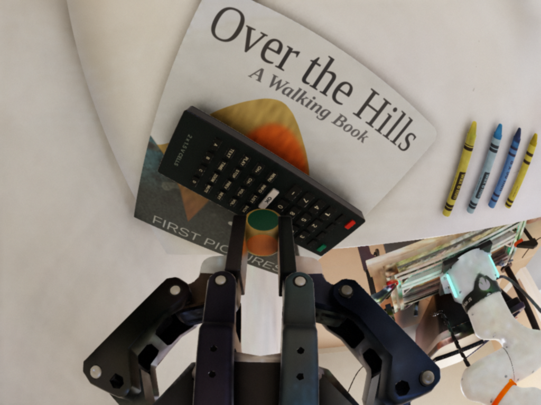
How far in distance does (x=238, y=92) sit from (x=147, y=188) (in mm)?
99

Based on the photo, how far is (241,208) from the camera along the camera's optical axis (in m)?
0.148

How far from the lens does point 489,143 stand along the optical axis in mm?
141

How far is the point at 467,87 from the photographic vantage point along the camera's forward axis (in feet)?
0.388

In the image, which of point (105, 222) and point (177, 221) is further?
point (177, 221)

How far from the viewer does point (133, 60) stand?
0.397ft

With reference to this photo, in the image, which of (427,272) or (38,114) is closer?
(38,114)

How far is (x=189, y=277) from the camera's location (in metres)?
0.287

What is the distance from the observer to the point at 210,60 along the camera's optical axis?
0.365 feet

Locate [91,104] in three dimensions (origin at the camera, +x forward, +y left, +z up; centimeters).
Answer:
(13.5, 13.1, 7.2)

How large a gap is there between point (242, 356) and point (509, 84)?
24.3 centimetres

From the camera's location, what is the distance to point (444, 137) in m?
0.145

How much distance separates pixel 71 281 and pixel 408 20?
10.21 inches

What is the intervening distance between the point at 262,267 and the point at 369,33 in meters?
0.201

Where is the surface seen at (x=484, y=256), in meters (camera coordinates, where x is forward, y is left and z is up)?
(0.486, -0.595, -0.149)

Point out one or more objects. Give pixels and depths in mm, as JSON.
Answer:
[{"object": "black remote control", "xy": [250, 170], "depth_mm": 132}, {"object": "yellow crayon", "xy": [459, 176], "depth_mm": 156}, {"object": "pale blue crayon", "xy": [493, 143], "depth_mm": 135}]

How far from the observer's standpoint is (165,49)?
4.67 inches

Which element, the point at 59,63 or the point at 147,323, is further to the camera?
the point at 59,63
